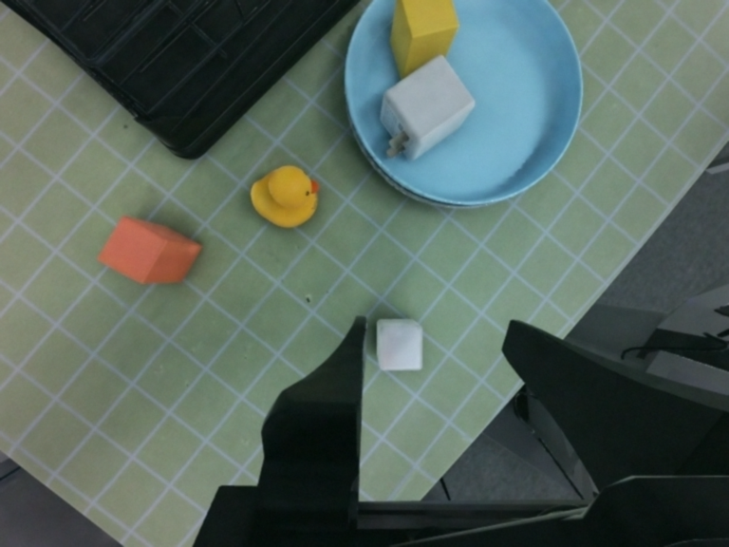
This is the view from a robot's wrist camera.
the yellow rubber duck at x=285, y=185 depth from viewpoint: 149 mm
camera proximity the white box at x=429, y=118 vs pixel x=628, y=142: the white box at x=429, y=118
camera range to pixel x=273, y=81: 185 mm
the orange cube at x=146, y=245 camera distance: 152 mm
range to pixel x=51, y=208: 183 mm
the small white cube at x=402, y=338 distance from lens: 165 mm
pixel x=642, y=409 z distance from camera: 66 mm
